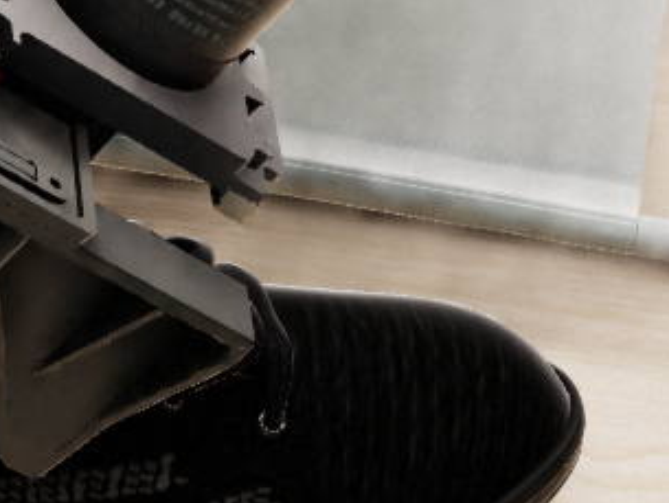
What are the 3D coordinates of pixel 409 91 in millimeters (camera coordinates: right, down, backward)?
(23, -49, -1032)

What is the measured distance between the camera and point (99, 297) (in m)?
0.77

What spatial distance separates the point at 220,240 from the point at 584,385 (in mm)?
115

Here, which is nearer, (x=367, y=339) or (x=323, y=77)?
(x=367, y=339)

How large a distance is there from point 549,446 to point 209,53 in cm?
16.3

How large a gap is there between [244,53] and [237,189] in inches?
1.87

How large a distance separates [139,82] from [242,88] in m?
0.04

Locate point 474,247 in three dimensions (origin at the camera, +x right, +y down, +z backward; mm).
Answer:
(41, -1, -988)

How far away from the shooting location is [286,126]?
1.01 m

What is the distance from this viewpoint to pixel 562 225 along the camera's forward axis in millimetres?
986

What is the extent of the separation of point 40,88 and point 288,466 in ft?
0.43

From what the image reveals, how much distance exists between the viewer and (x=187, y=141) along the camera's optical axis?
76.4 centimetres

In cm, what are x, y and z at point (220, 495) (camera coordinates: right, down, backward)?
(-2.8, 6.0, -82.9)

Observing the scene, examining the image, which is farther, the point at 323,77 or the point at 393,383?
the point at 323,77

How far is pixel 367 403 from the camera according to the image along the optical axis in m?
0.85

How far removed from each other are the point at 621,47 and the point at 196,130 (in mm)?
323

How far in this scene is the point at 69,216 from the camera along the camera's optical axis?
735mm

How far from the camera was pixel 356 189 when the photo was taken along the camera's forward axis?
989mm

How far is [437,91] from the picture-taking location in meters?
1.03

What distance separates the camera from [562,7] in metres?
1.07
